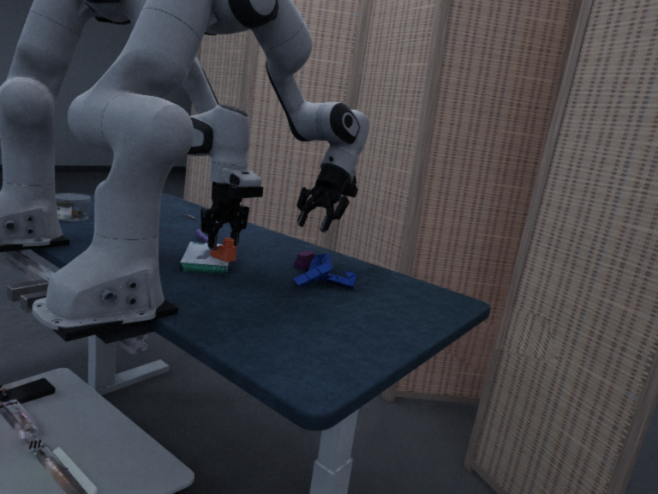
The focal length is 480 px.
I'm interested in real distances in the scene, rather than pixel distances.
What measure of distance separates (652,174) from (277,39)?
0.947m

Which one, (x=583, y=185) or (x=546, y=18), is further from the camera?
(x=546, y=18)

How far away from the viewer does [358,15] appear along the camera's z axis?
81.60 inches

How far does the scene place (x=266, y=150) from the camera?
2.240m

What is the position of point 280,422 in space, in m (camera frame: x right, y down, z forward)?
(-0.186, 0.674, 1.845)

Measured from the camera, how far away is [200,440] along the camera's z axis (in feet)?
5.535

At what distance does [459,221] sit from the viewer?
6.299 feet

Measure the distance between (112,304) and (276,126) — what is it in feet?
4.987

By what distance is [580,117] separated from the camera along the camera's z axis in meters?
1.341

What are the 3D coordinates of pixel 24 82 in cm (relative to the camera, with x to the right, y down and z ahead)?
(-66.5, -35.8, 104.6)

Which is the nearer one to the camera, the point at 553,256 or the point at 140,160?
the point at 140,160

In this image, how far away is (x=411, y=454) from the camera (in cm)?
176.6

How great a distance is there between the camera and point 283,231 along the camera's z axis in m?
2.342

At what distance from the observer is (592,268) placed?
1303 millimetres

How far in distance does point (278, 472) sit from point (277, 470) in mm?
12

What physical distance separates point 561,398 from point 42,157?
5.009ft

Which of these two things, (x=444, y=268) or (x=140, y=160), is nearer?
(x=140, y=160)
